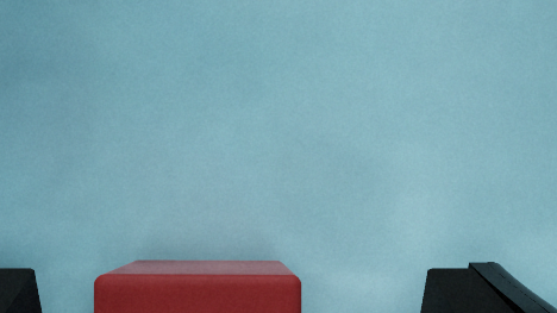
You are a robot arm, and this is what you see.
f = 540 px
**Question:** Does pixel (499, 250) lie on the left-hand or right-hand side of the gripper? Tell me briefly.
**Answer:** To grasp pixel (499, 250), the jaws have to slide right.

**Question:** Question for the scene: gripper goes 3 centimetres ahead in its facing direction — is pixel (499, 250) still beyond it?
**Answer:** no

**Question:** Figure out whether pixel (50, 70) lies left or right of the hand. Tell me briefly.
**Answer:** To bring the tool in line with pixel (50, 70), nudge it left.

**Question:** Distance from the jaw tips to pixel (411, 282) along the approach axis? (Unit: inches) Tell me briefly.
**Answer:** Measured along the approach axis, the fingertips are short of pixel (411, 282) by 0.5 inches.

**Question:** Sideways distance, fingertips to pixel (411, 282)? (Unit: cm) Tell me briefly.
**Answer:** The side-to-side move that centers the gripper on pixel (411, 282) is 4.0 centimetres right.

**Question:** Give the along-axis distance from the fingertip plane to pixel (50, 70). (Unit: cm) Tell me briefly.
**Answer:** The axial distance from the jaws to pixel (50, 70) is 3.2 centimetres.

